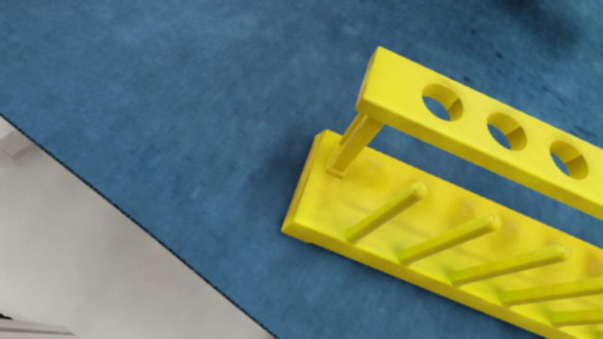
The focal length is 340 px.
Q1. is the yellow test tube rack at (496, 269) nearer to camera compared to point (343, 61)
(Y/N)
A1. Y

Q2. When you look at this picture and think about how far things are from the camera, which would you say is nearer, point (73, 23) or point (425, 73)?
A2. point (425, 73)

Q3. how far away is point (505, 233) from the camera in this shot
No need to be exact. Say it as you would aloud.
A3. twenty-two centimetres

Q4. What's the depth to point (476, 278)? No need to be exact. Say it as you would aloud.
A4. eighteen centimetres

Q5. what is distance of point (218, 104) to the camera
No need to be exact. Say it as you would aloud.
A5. twenty-two centimetres

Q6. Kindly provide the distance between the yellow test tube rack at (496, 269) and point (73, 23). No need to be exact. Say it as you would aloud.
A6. twenty-eight centimetres

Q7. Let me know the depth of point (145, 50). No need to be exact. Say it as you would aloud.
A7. twenty-three centimetres

